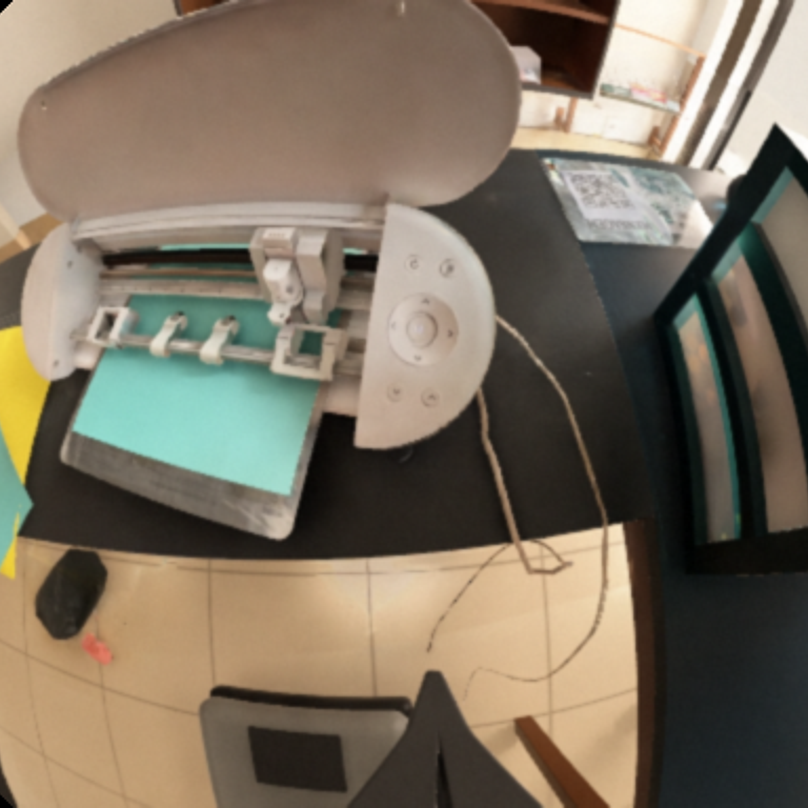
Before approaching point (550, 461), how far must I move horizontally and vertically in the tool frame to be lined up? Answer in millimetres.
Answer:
88 millimetres right, 10 millimetres up
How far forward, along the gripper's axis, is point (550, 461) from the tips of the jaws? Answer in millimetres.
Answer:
~173 millimetres
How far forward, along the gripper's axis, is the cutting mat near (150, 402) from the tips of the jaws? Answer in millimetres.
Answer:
~158 millimetres
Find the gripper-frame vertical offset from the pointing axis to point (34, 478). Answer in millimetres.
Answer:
17 millimetres down
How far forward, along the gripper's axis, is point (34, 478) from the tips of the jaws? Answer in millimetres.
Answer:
~148 millimetres
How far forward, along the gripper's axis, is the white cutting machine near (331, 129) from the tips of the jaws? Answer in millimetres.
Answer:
~131 millimetres
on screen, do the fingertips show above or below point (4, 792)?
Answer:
above
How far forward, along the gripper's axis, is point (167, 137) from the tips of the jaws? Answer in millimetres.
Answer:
~138 millimetres
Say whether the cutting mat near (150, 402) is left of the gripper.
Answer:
yep
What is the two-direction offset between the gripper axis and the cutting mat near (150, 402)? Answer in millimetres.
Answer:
205 millimetres left, 56 millimetres up
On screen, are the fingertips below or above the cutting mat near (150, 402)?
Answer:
below
